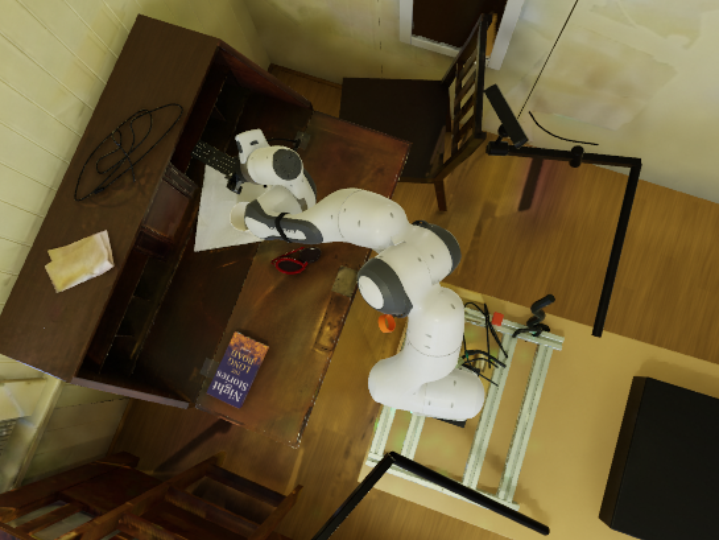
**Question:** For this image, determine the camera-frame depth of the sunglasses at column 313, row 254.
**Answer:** 163 centimetres

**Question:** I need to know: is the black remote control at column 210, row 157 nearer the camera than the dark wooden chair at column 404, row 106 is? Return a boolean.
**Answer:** true

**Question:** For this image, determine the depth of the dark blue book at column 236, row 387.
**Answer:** 155 centimetres

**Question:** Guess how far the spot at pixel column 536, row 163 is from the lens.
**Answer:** 246 centimetres

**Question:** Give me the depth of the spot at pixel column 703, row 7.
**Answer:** 140 centimetres

